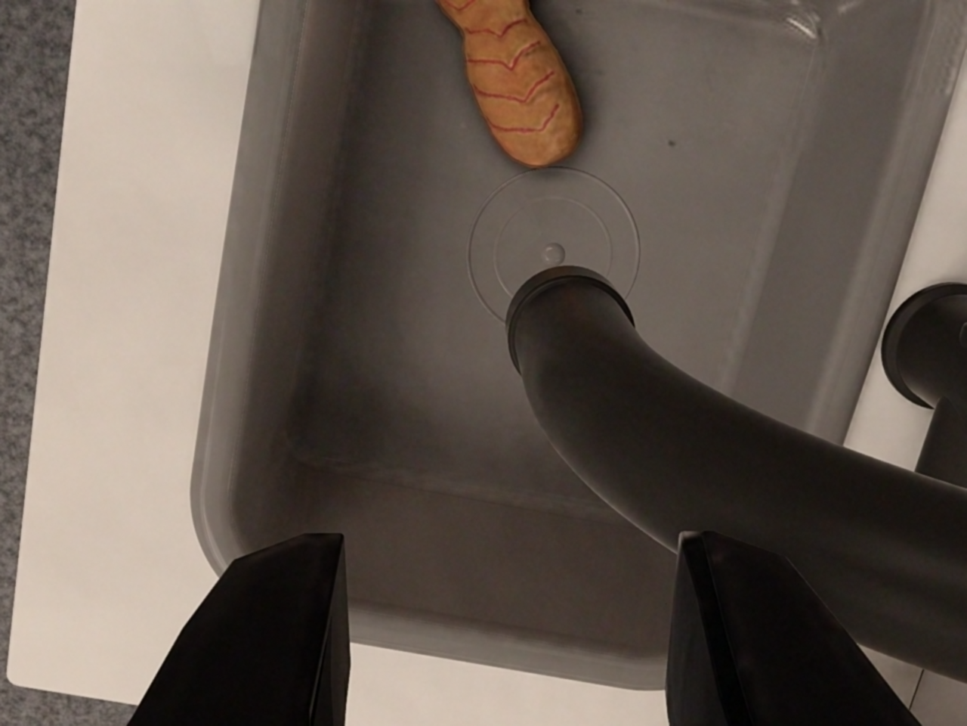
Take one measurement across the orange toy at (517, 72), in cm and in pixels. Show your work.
Real span ≈ 3.0 cm
Edges: (470, 91), (560, 56)
Span in pixels = √((560 − 470)² + (91 − 56)²) = 97 px
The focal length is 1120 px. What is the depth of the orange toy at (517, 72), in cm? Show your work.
Depth = focal length × real span ÷ span in pixels = 1120 × 3.0 ÷ 97 = 34.6 cm
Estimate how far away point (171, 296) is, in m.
0.31
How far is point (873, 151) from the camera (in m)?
0.31
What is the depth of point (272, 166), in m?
0.29
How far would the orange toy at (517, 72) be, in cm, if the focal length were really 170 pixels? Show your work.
Depth = focal length × real span ÷ span in pixels = 170 × 3.0 ÷ 97 = 5.3 cm
